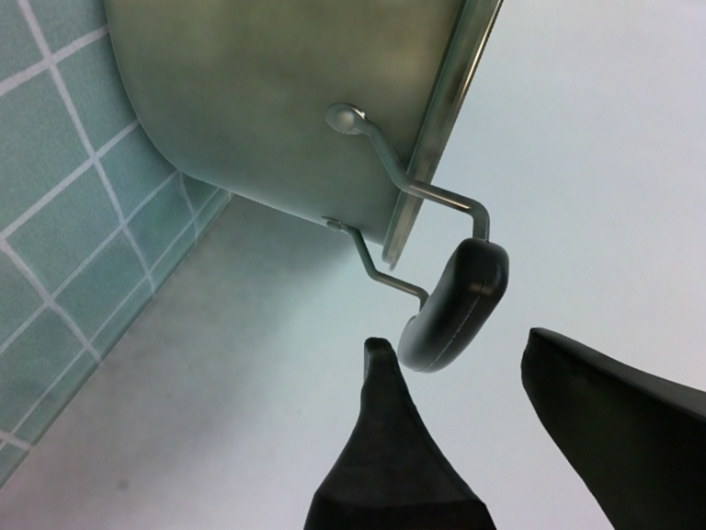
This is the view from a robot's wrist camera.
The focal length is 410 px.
(1) how far away is the spot at [104, 282] from the camera in this shot
Solution: 183 mm
(2) how far away is the pot at pixel [357, 97] from the camera in this shot
Solution: 125 mm
(3) how far away is the spot at [677, 455] from the camera in this shot
Solution: 79 mm
(4) how far away is the spot at [330, 61] from the camera in this shot
Solution: 120 mm
(5) how far away is the spot at [101, 56] from the camera in this shot
Solution: 142 mm
